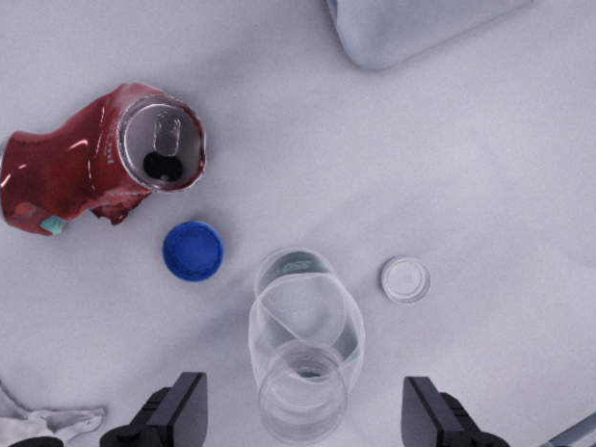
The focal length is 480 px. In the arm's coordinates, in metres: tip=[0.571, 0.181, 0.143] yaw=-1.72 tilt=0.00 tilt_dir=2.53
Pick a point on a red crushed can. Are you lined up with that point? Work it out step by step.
Red crushed can: pixel (170, 143)
Spot straight below the gripper: (305, 289)
Error right in the image ≈ -0.079 m
Error up in the image ≈ 0.090 m
Image right, in the arm's axes = (cos(yaw), sin(yaw)) = (cos(-1.72), sin(-1.72)) = (-0.149, -0.989)
Image up, in the arm's axes = (-sin(yaw), cos(yaw)) = (0.989, -0.149)
Move = error right * image right + error up * image up = -0.079 * (-0.149, -0.989) + 0.090 * (0.989, -0.149) = (0.101, 0.065) m
Goal = tip + move = (0.571, 0.181) + (0.101, 0.065) = (0.672, 0.246) m
Distance to move = sqrt(0.101^2 + 0.065^2) = 0.120 m
Lined up (within 0.02 m)? 0.120 >= 0.02, so no
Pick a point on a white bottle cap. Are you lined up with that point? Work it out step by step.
White bottle cap: pixel (401, 273)
Spot straight below the gripper: (305, 289)
Error right in the image ≈ 0.065 m
Error up in the image ≈ 0.012 m
Image right, in the arm's axes = (cos(yaw), sin(yaw)) = (cos(-1.72), sin(-1.72)) = (-0.149, -0.989)
Image up, in the arm's axes = (-sin(yaw), cos(yaw)) = (0.989, -0.149)
Move = error right * image right + error up * image up = 0.065 * (-0.149, -0.989) + 0.012 * (0.989, -0.149) = (0.002, -0.066) m
Goal = tip + move = (0.571, 0.181) + (0.002, -0.066) = (0.573, 0.115) m
Distance to move = sqrt(0.002^2 + (-0.066)^2) = 0.066 m
Lined up (within 0.02 m)? 0.066 >= 0.02, so no
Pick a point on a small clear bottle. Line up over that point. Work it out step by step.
Small clear bottle: pixel (304, 392)
Spot straight below the gripper: (305, 289)
Error right in the image ≈ 0.000 m
Error up in the image ≈ -0.024 m
Image right, in the arm's axes = (cos(yaw), sin(yaw)) = (cos(-1.72), sin(-1.72)) = (-0.149, -0.989)
Image up, in the arm's axes = (-sin(yaw), cos(yaw)) = (0.989, -0.149)
Move = error right * image right + error up * image up = 0.000 * (-0.149, -0.989) + (-0.024) * (0.989, -0.149) = (-0.024, 0.004) m
Goal = tip + move = (0.571, 0.181) + (-0.024, 0.004) = (0.547, 0.185) m
Distance to move = sqrt((-0.024)^2 + 0.004^2) = 0.024 m
Lined up before the move (within 0.02 m)? 0.024 >= 0.02, so no
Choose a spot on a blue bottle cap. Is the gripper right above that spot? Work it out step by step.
Blue bottle cap: pixel (187, 248)
Spot straight below the gripper: (305, 289)
Error right in the image ≈ -0.081 m
Error up in the image ≈ 0.026 m
Image right, in the arm's axes = (cos(yaw), sin(yaw)) = (cos(-1.72), sin(-1.72)) = (-0.149, -0.989)
Image up, in the arm's axes = (-sin(yaw), cos(yaw)) = (0.989, -0.149)
Move = error right * image right + error up * image up = -0.081 * (-0.149, -0.989) + 0.026 * (0.989, -0.149) = (0.038, 0.076) m
Goal = tip + move = (0.571, 0.181) + (0.038, 0.076) = (0.609, 0.257) m
Distance to move = sqrt(0.038^2 + 0.076^2) = 0.085 m
Lined up (within 0.02 m)? 0.085 >= 0.02, so no
